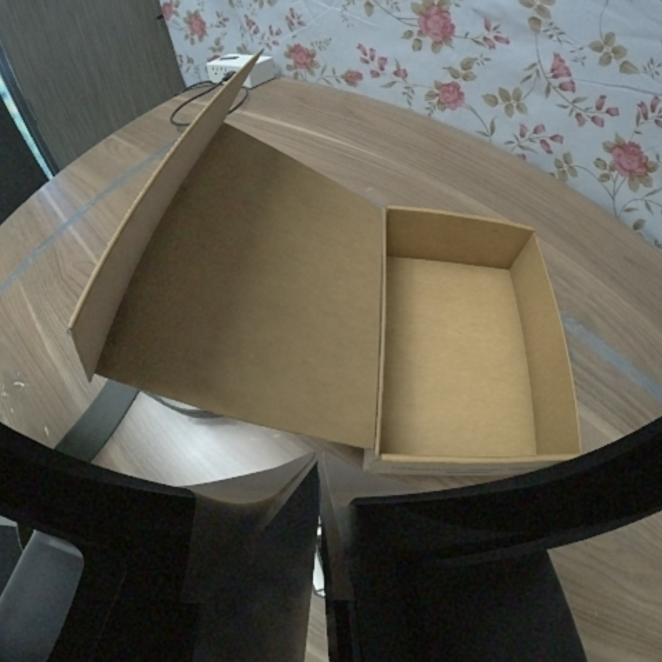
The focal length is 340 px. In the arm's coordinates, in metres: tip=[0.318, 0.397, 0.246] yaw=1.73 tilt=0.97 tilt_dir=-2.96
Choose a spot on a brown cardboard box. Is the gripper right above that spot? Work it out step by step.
Brown cardboard box: pixel (277, 283)
Where the gripper would land: (330, 487)
Gap right in the image ≈ -0.027 m
Gap up in the image ≈ 0.098 m
Image right, in the arm's axes = (cos(yaw), sin(yaw)) = (cos(1.73), sin(1.73)) = (-0.159, 0.987)
Image up, in the arm's axes = (-sin(yaw), cos(yaw)) = (-0.987, -0.159)
Move = gap right × image right + gap up × image up = -0.027 × (-0.159, 0.987) + 0.098 × (-0.987, -0.159) = (-0.092, -0.042) m
Target = tip + move = (0.318, 0.397) + (-0.092, -0.042) = (0.226, 0.355) m
Distance to move = √((-0.092)² + (-0.042)²) = 0.101 m
Lined up (within 0.02 m)? 0.101 ≥ 0.02, so no
